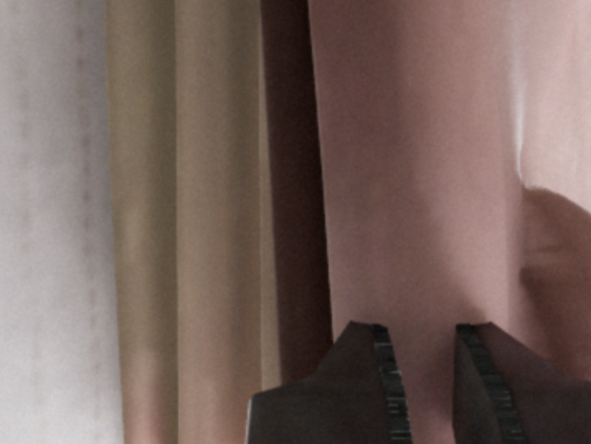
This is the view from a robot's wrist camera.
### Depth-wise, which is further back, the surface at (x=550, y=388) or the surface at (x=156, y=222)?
the surface at (x=156, y=222)

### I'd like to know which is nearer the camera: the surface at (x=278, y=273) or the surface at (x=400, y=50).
the surface at (x=400, y=50)

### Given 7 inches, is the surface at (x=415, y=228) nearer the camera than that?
yep

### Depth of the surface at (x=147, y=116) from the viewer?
5.9 inches

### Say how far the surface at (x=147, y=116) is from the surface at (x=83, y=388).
1.6 inches

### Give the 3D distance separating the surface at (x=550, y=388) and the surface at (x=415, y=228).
1.0 inches

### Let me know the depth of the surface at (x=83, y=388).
6.2 inches

